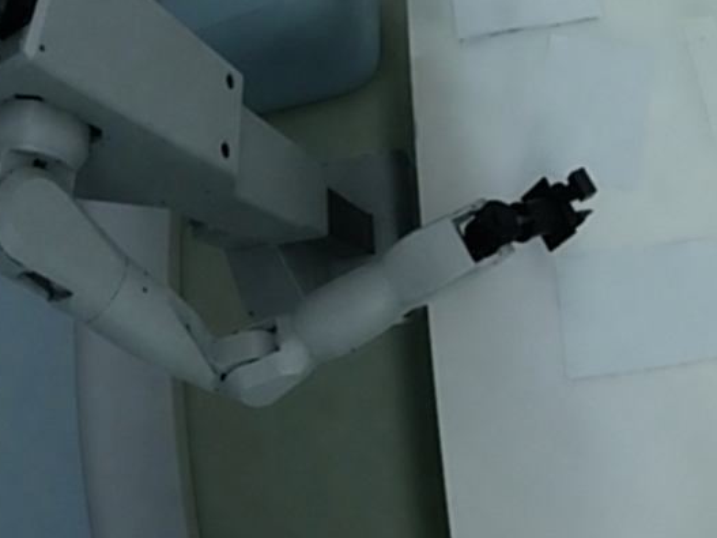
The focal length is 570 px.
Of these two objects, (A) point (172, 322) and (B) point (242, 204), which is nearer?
(A) point (172, 322)

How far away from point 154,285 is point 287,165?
49.8 centimetres

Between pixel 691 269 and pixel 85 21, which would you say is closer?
pixel 85 21

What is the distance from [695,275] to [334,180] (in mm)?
1134

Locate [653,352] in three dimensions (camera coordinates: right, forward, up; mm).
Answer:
(496, 878, -152)

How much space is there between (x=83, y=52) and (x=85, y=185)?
1.141 feet

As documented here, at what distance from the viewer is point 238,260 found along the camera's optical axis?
158.1 centimetres

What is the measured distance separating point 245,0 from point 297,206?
730 mm

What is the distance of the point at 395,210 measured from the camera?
165.1cm

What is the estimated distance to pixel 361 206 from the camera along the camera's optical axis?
1697 millimetres

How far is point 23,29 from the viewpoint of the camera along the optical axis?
515mm

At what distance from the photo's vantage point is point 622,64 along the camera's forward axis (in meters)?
0.966

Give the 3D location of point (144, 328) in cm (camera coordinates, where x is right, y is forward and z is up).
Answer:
(-28.8, 73.4, -8.3)

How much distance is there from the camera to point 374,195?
1682 mm

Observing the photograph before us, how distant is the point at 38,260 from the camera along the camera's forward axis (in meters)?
0.604

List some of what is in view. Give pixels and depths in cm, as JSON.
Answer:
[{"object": "paper sheet", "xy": [580, 125], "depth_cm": 98.1}]

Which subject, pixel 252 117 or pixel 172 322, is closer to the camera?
pixel 172 322

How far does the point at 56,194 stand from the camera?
2.065 feet
